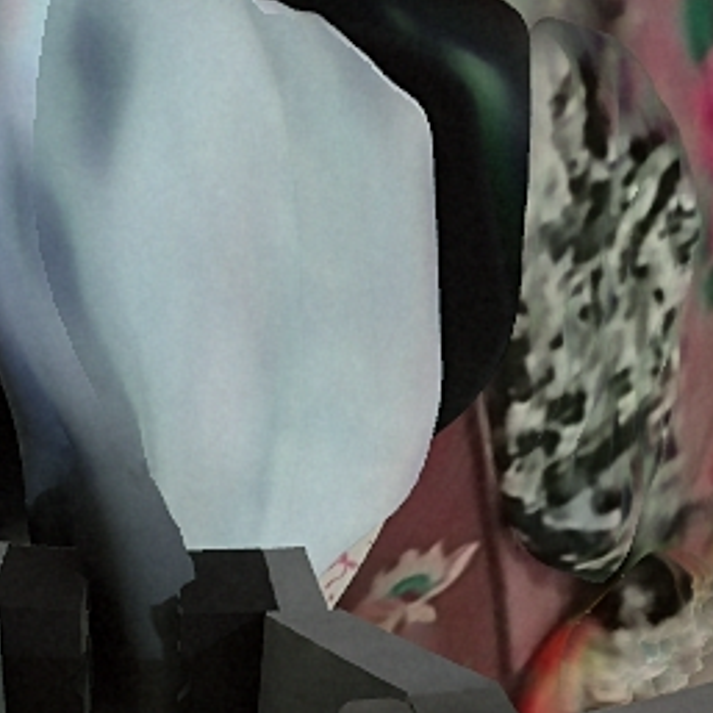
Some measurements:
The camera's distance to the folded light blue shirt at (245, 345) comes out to 151 mm.
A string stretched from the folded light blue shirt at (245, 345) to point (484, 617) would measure 760 mm.
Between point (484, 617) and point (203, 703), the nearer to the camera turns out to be point (203, 703).
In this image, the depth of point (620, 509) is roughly 862 mm.
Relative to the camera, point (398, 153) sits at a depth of 291 mm.
